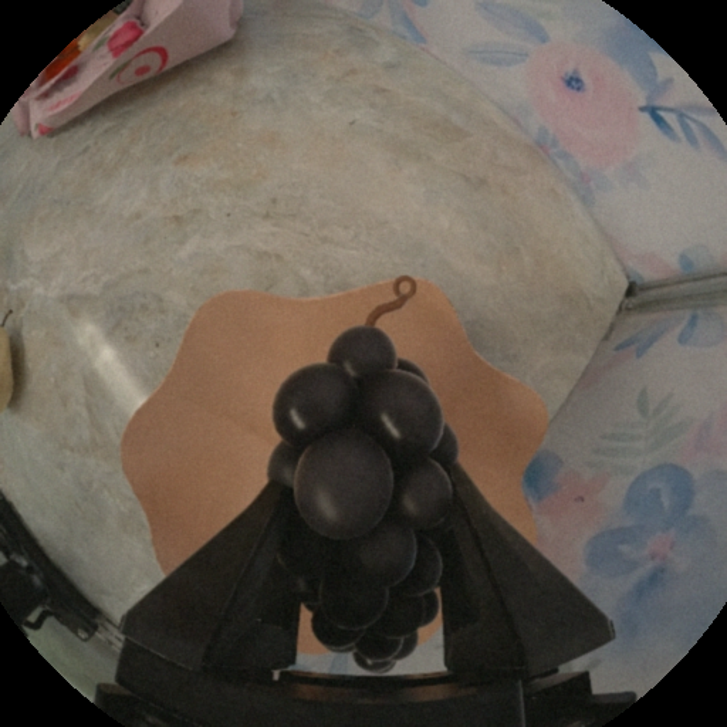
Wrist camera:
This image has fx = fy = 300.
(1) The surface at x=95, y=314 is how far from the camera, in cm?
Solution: 16.7 cm
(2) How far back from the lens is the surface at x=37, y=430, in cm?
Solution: 15.5 cm
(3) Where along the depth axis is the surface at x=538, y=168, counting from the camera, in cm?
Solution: 22.6 cm
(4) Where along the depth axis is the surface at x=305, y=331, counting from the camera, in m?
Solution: 0.148 m
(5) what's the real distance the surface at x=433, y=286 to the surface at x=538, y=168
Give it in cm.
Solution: 24.2 cm
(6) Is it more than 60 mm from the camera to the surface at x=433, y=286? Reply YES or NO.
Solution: YES
